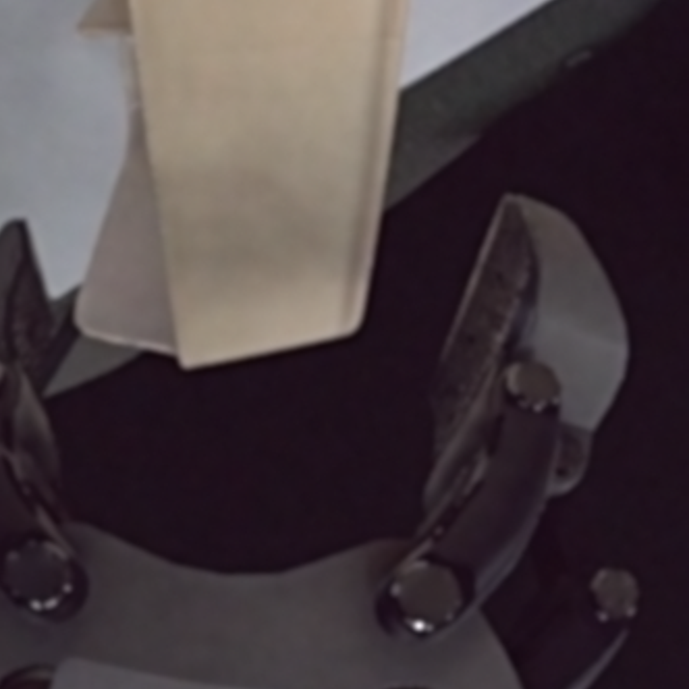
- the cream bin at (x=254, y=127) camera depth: 12 cm
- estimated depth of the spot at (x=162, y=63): 10 cm
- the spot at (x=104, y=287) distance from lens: 21 cm
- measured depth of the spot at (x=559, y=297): 9 cm
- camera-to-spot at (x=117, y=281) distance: 21 cm
